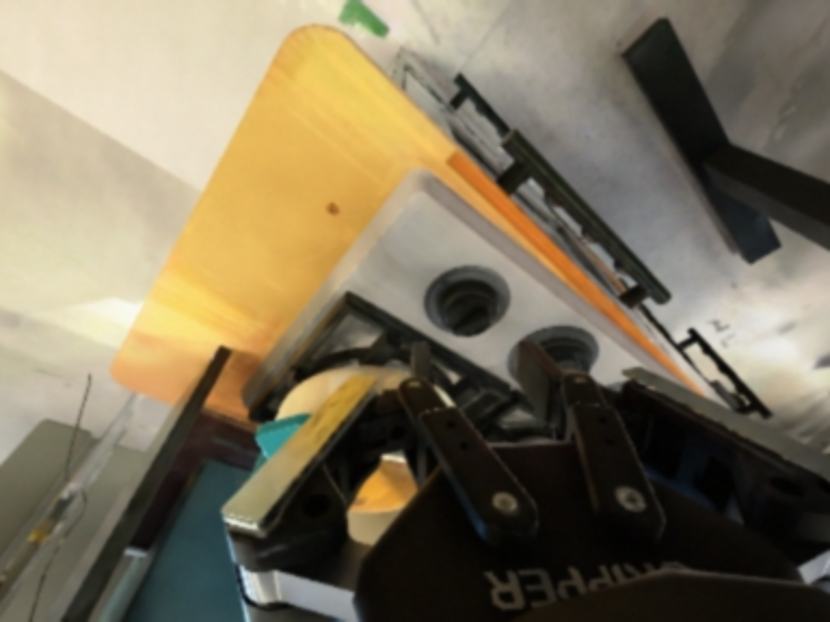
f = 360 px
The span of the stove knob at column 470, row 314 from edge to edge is 1.4 inches.
